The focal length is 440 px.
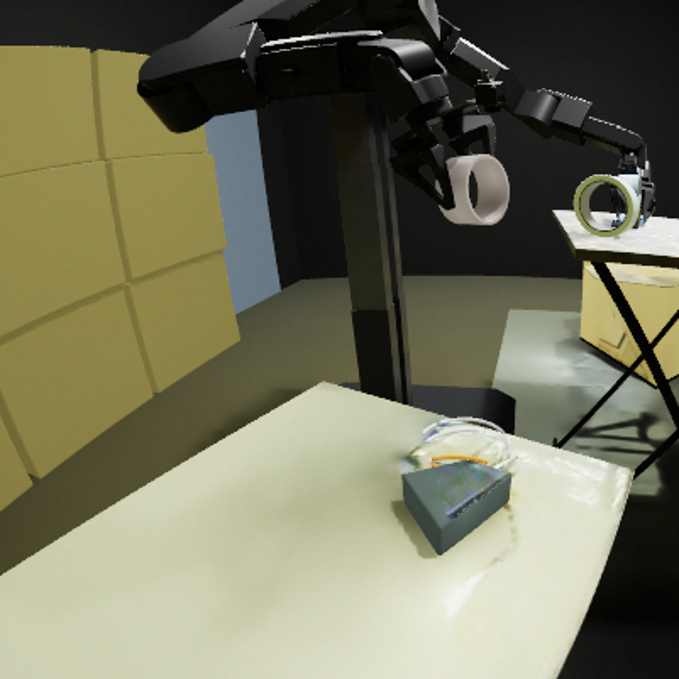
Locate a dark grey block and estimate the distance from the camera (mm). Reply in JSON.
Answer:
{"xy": [459, 505], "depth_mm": 277}

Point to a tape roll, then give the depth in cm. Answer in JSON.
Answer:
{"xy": [493, 178], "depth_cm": 49.1}

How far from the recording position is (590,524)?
0.27 meters

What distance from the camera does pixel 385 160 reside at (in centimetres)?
86.8

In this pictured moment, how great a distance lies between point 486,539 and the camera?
27.8 centimetres

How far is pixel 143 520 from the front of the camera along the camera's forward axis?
348mm

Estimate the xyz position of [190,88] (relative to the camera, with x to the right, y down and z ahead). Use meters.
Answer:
(-0.200, -0.333, 0.491)

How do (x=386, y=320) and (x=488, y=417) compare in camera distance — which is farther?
(x=488, y=417)

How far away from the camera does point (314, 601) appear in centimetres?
24.9

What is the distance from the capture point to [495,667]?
0.589ft

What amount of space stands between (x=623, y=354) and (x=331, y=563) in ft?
6.46

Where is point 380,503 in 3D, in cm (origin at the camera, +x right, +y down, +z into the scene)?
(3.2, 13.4, 33.6)

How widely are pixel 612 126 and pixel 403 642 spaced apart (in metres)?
1.09

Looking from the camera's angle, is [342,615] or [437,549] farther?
[437,549]

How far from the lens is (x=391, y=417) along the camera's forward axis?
46.9 cm

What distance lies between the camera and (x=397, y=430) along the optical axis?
0.44 meters

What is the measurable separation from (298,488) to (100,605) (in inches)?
7.92

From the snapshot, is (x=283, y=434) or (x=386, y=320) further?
(x=386, y=320)

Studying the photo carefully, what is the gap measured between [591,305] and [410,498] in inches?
82.41
